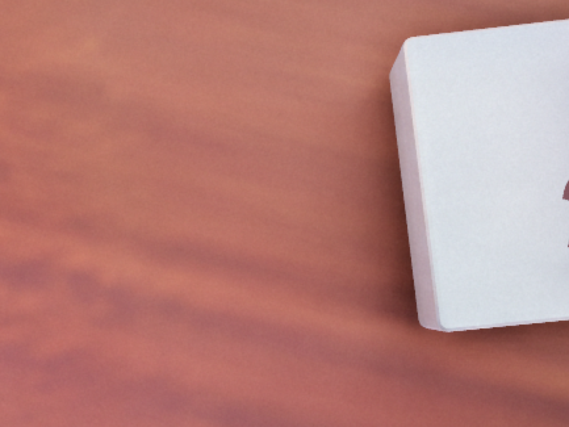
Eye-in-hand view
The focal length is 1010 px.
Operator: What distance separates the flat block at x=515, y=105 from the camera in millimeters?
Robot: 105 mm
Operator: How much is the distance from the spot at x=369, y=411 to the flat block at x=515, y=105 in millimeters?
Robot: 38 mm
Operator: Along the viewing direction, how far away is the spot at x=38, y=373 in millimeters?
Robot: 117 mm
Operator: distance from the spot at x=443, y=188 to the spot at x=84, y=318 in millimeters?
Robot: 44 mm
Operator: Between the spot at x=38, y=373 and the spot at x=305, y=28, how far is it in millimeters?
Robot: 52 mm
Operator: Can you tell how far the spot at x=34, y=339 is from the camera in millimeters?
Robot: 117 mm
